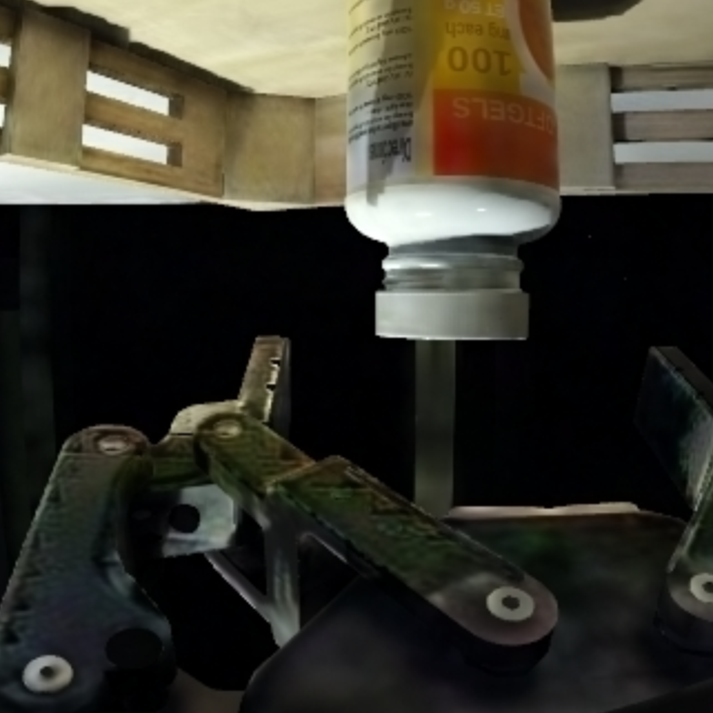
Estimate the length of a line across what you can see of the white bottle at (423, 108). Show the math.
True size ≈ 5.3 cm
Endpoints: (346, 108), (557, 110)
Size in the image = √((557 - 346)² + (110 - 108)²) = 211 px
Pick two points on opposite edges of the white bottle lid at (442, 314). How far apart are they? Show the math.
True size ≈ 3.8 cm
Endpoints: (375, 314), (528, 314)
Size in the image = 528 - 375 = 153 px
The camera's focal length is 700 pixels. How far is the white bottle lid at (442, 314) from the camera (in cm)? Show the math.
Distance from the camera = focal length · true size / size in the image = 700 · 3.8 / 153 = 17.4 cm
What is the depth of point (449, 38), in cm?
15.0
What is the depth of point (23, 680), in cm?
6.3
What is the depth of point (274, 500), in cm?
9.4
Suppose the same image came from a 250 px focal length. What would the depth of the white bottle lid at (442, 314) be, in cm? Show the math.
Distance from the camera = focal length · true size / size in the image = 250 · 3.8 / 153 = 6.2 cm
